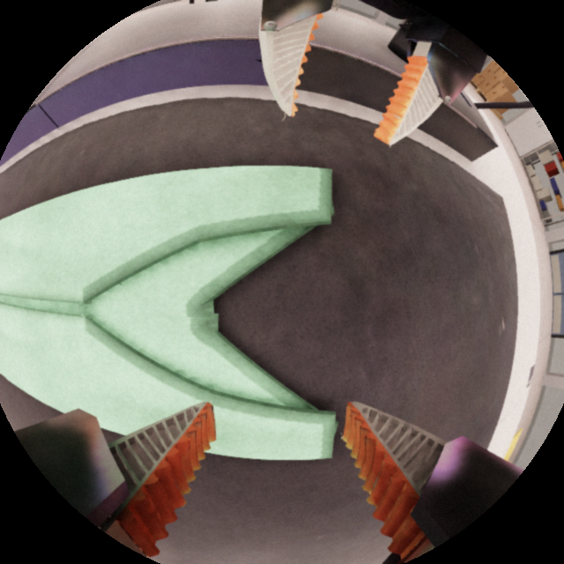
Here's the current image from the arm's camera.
What's the distance from my viewpoint to the surface at 329,77? Answer in mm. Answer in JSON.

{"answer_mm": 122}

Depth reading at the surface at 107,144? Answer in mm. Answer in JSON.

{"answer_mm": 98}

Along the viewing direction, how far away is the surface at 307,148? Answer in mm. Answer in JSON.

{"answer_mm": 119}

Work out how far the surface at 250,465 is from the camera's viewpoint. Answer in mm. Answer in JSON.

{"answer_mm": 96}

What's the z-distance of the surface at 320,303 from the camera? Answer in mm. Answer in JSON.

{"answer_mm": 112}

How far off is the surface at 226,262 from whoever took this picture? Answer in mm. Answer in JSON.

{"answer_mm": 101}

